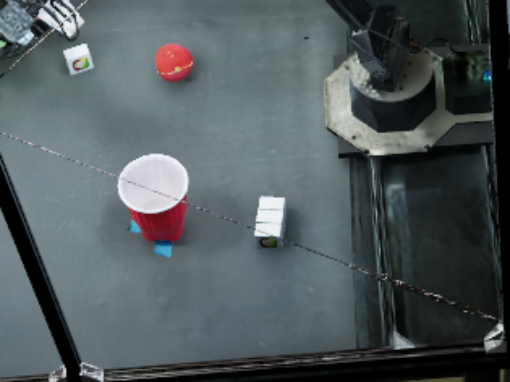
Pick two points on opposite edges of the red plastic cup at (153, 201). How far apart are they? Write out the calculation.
Real span ≈ 12.8 cm
Edge pixels: (153, 155), (153, 242)
Span in the image = 242 - 155 = 87 px
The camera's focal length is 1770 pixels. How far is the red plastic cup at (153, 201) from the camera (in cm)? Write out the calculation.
Distance from the camera = focal length * real span / span in the image = 1770 * 12.8 / 87 = 260.4 cm
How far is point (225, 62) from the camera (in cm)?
273.8
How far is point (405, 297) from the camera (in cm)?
249.8
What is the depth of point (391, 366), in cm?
244.3
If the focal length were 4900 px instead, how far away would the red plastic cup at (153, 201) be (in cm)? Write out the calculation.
Distance from the camera = focal length * real span / span in the image = 4900 * 12.8 / 87 = 720.9 cm
